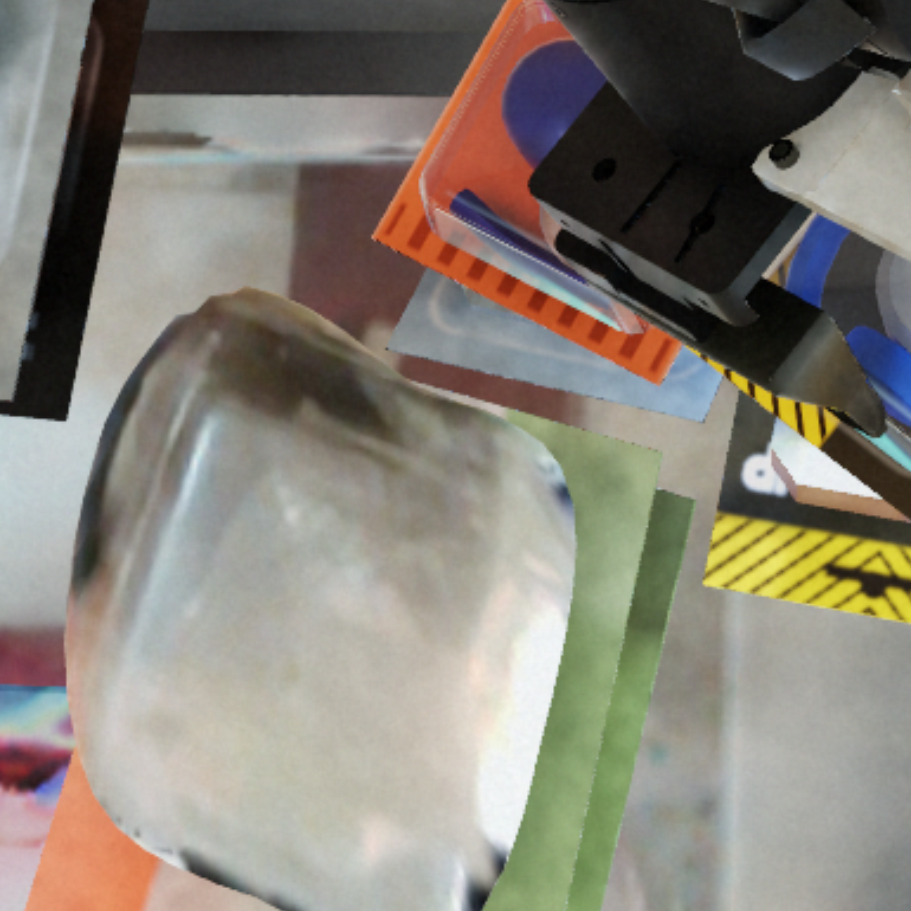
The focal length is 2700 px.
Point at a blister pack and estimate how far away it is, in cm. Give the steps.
Location: (363, 632)
Opposite edges: (66, 609), (605, 725)
Span in the image = √((605 - 66)² + (725 - 609)²) = 551 px
Physical span ≈ 12.9 cm
Depth = focal length · physical span / span in the image = 2700 · 12.9 / 551 = 63.2 cm
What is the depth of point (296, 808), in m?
0.596
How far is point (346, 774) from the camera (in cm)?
59.7
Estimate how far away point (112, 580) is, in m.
0.609
